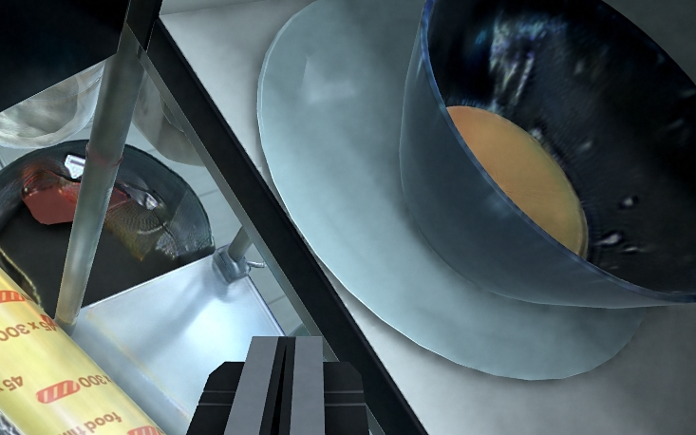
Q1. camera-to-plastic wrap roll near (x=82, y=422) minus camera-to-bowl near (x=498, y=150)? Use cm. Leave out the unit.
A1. 31.5

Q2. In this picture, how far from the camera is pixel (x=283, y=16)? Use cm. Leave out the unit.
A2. 34.1

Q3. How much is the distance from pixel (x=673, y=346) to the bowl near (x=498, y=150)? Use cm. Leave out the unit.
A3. 14.1

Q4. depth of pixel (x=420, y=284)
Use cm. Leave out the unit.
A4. 28.3

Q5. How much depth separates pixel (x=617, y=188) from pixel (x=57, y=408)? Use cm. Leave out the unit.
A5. 31.4

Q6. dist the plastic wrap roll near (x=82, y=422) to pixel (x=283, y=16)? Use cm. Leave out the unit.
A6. 50.2

